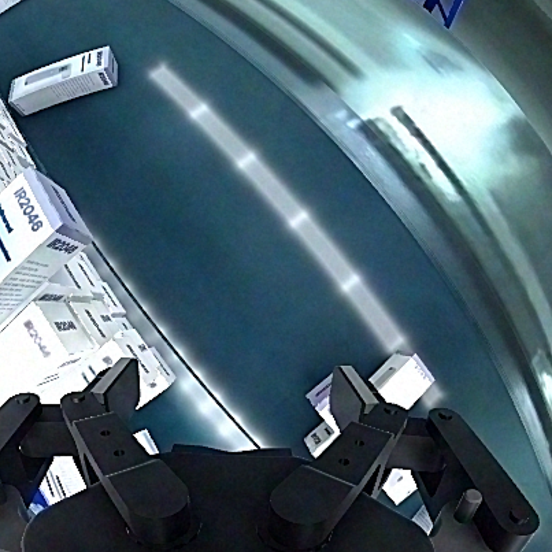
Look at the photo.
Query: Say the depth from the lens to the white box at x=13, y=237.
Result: About 14.7 centimeters
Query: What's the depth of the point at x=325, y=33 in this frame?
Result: About 46.1 centimeters
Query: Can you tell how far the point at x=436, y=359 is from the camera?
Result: About 42.9 centimeters
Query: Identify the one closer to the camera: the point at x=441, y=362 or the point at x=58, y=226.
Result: The point at x=58, y=226
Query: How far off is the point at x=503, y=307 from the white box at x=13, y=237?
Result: About 59.0 centimeters
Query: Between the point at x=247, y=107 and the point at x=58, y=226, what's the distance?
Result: About 36.1 centimeters
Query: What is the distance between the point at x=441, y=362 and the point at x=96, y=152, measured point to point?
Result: About 56.7 centimeters
